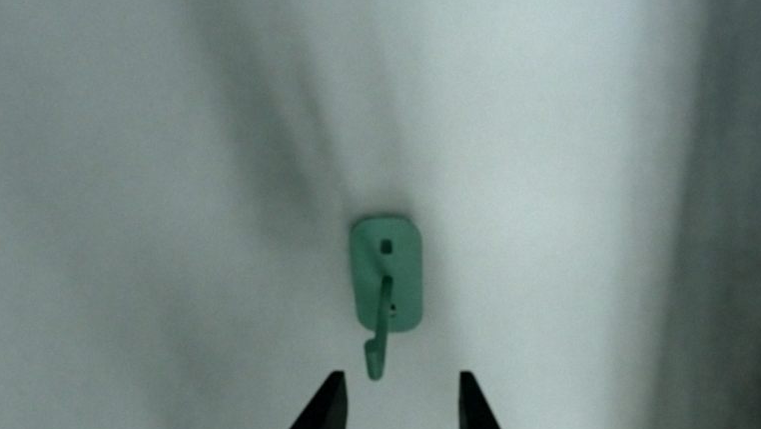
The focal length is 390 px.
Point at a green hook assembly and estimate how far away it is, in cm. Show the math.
Position in the image: (373, 302)
Edges: (354, 301), (423, 294)
Apparent size = sqrt((423 - 354)^2 + (301 - 294)^2) = 69 px
Actual size: about 2.3 cm
Depth = focal length * actual size / apparent size = 390 * 2.3 / 69 = 13.0 cm
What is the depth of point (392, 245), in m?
0.124
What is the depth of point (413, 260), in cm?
12.6
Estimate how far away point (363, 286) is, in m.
0.130
